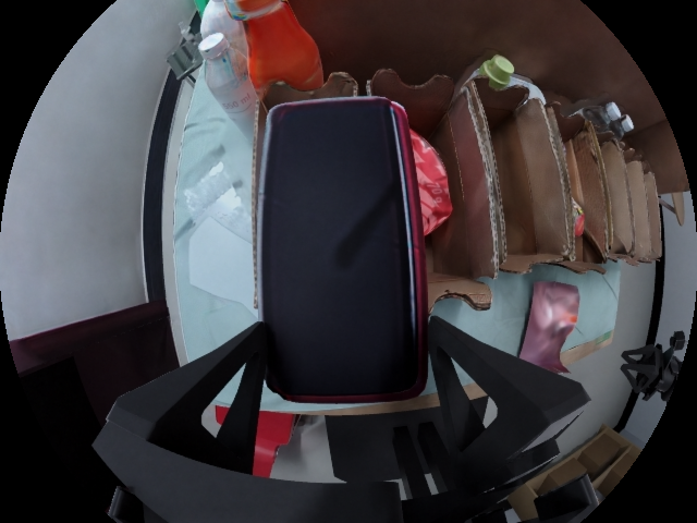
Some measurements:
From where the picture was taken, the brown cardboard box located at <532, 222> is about 25.7cm away.
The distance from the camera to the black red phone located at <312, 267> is 11.2cm.
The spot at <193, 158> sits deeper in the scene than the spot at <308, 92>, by 17.7cm.
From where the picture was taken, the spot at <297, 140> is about 12.0cm away.
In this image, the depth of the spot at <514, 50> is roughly 18.7cm.
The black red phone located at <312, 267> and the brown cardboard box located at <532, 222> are 30.8cm apart.
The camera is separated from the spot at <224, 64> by 18.8cm.
